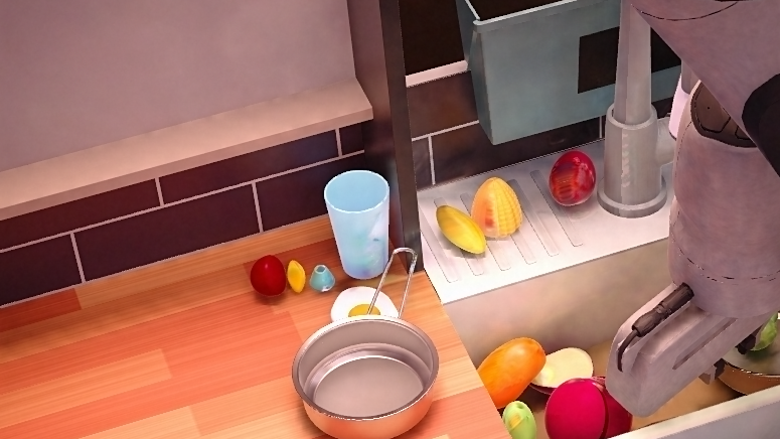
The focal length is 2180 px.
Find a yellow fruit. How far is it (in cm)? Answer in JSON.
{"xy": [466, 234], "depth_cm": 150.7}
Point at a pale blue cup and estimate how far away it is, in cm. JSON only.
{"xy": [348, 196], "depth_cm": 149.3}
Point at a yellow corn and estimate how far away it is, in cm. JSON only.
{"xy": [489, 216], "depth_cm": 151.7}
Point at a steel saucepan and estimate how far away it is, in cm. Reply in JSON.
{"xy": [340, 361], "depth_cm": 144.4}
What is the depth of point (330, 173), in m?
1.528
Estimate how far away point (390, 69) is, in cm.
138.3
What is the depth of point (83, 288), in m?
1.508
